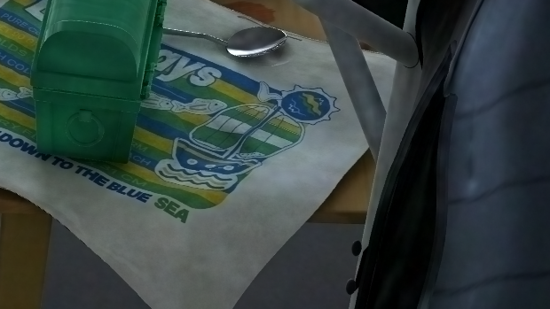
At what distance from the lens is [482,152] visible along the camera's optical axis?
1.56 metres

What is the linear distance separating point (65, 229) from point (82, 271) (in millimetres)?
65

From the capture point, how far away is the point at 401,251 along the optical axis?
63.02 inches

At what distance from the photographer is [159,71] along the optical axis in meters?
2.17

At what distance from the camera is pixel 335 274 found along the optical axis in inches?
112.33

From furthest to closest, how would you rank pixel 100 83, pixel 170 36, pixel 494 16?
pixel 170 36
pixel 100 83
pixel 494 16

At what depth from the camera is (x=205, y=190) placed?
2050mm

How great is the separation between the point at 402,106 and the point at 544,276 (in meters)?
0.15

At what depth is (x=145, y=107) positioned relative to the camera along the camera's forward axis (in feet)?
6.99

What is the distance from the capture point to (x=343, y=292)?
2.83 metres

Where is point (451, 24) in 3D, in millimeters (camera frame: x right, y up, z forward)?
(95, 70, 1598)

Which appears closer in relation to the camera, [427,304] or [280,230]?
[427,304]

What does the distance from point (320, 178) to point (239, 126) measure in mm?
81

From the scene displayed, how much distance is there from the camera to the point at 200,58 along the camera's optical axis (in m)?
2.19

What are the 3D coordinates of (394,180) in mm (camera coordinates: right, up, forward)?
(65, -14, 1607)

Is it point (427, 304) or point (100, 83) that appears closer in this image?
point (427, 304)

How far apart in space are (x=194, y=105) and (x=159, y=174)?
8.9cm

